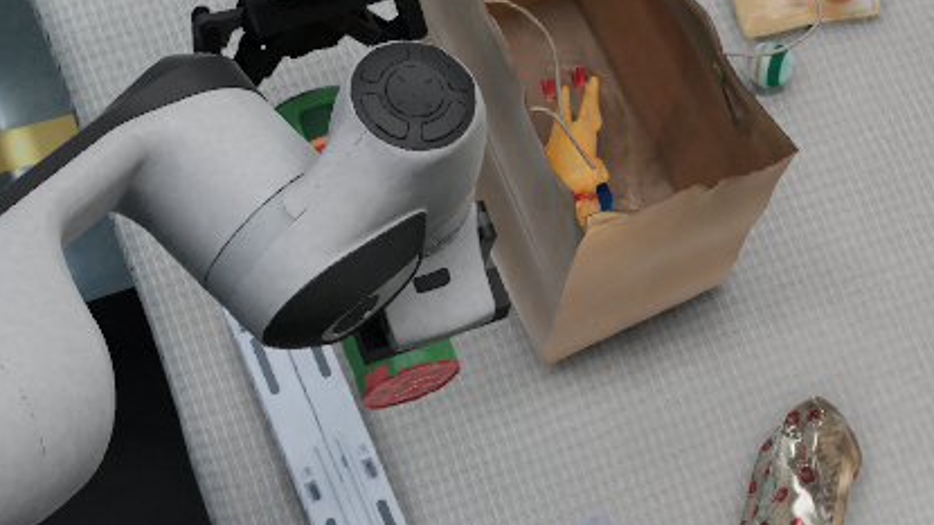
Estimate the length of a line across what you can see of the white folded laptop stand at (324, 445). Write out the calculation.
Real size ≈ 6.2 cm
Edge pixels: (286, 461), (366, 428)
Size in the image = √((366 − 286)² + (461 − 428)²) = 87 px
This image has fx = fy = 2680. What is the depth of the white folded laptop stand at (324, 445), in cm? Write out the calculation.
Distance from the camera = focal length × real size ÷ size in the image = 2680 × 6.2 ÷ 87 = 191.0 cm
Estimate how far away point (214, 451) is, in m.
1.94
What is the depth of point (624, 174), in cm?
208.7
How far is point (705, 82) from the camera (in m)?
1.91
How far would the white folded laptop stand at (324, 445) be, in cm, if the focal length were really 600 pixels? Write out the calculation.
Distance from the camera = focal length × real size ÷ size in the image = 600 × 6.2 ÷ 87 = 42.8 cm
